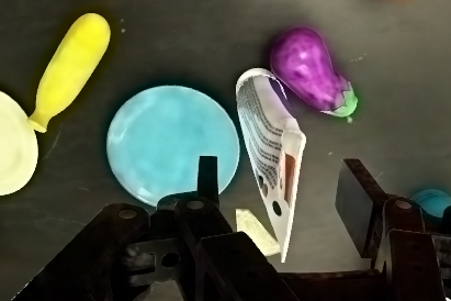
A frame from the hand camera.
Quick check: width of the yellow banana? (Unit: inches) 1.2 inches
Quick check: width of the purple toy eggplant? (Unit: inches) 1.3 inches
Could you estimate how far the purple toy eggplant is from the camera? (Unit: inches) 11.2 inches
